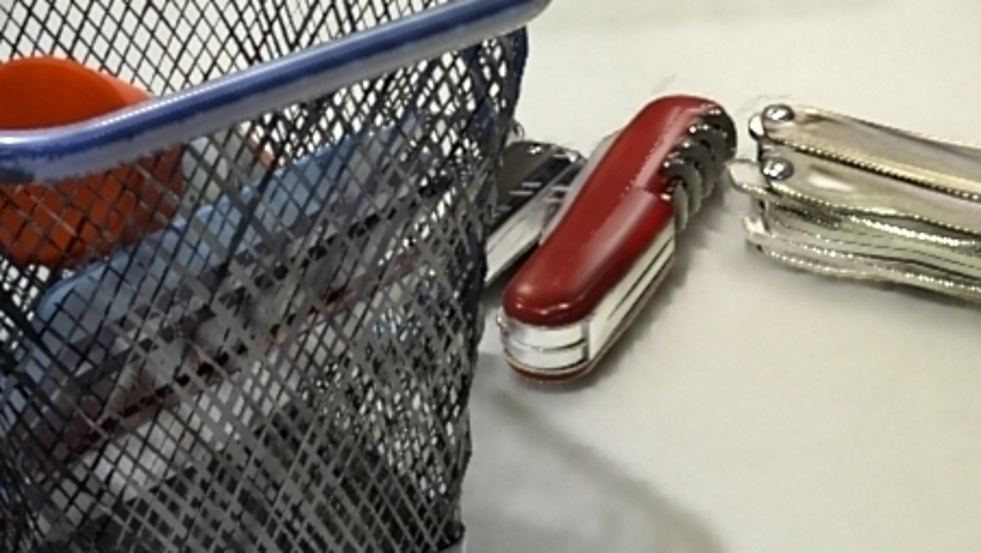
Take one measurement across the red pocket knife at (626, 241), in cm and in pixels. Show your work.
Real size ≈ 2.5 cm
Edges: (554, 198), (669, 266)
Size in the image = √((669 - 554)² + (266 - 198)²) = 134 px
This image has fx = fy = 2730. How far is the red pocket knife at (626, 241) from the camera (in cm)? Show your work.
Distance = focal length · real size / size in the image = 2730 · 2.5 / 134 = 50.9 cm
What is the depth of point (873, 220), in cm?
50.8
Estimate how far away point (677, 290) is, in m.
0.514
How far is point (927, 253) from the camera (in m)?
0.510
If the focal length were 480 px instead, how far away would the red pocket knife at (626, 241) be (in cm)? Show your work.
Distance = focal length · real size / size in the image = 480 · 2.5 / 134 = 9.0 cm
